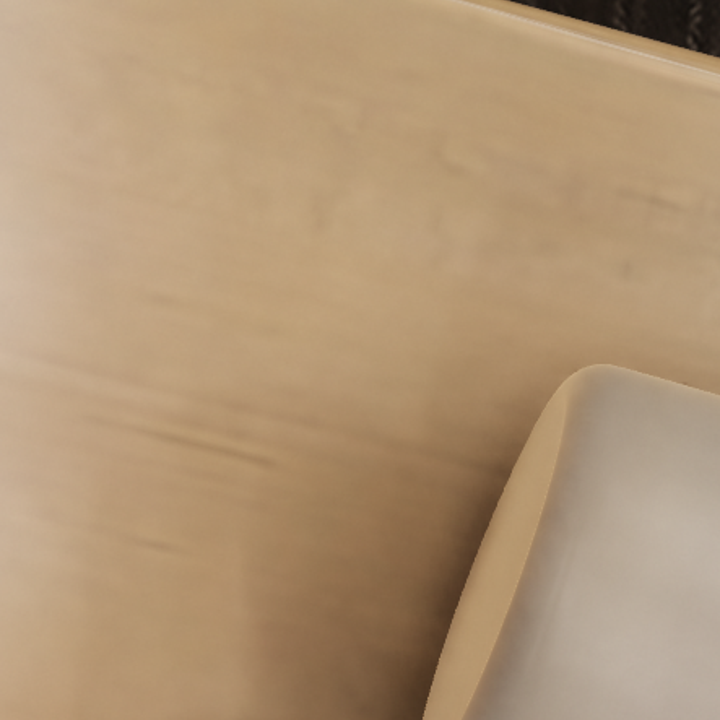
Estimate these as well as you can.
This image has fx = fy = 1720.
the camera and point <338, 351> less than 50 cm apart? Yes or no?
Yes.
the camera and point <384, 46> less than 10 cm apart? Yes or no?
No.
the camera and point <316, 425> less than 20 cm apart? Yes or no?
No.
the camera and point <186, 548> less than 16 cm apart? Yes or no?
No.
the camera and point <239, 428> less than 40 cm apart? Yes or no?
Yes.
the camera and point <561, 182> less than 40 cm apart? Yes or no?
Yes.
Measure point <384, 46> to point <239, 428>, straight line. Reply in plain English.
The distance is about 7.6 cm.
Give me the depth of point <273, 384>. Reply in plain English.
32.2 cm from the camera.
